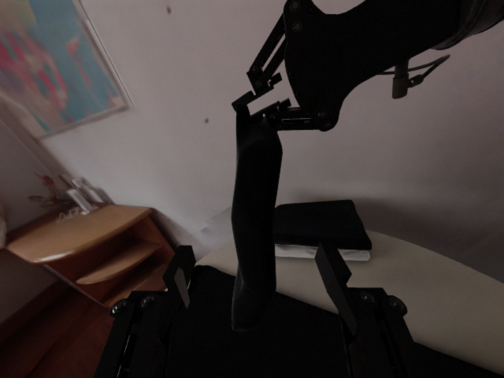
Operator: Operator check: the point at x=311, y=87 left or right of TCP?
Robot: Right.
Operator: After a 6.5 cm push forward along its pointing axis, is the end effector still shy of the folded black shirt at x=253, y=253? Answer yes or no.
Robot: No
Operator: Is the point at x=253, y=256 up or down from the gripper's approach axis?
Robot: Go down.
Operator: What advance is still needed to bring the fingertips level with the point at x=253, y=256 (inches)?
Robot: Roughly 1.4 in ahead of the tips.
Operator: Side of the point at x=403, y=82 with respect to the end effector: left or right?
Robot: Should be right.
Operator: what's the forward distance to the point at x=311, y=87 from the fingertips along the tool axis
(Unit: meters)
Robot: Looks like 0.086 m.
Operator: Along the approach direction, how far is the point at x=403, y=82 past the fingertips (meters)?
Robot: Roughly 0.085 m ahead of the tips.
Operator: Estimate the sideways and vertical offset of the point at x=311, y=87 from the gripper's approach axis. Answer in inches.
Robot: Go 1.7 in right and 3.2 in up.
